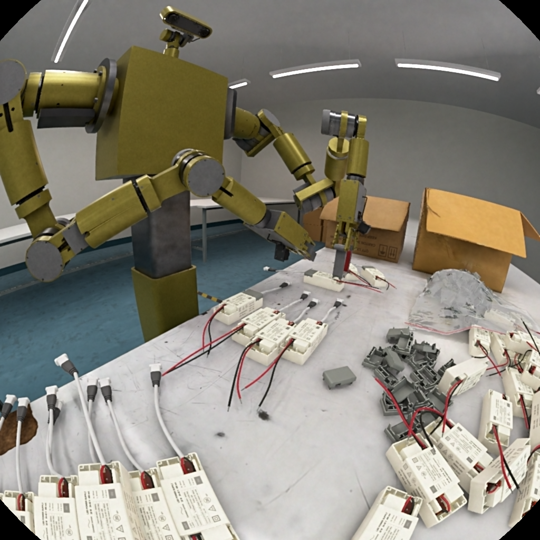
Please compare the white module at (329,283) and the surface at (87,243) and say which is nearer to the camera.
the surface at (87,243)
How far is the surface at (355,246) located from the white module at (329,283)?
approx. 11.6 cm
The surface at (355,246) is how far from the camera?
approx. 57.5 cm
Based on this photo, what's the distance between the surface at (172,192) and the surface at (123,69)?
approx. 32.5 cm
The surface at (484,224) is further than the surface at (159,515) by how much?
approx. 46.3 cm
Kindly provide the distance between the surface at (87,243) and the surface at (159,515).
approx. 36.5 cm
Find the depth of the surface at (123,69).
approx. 31.5 cm
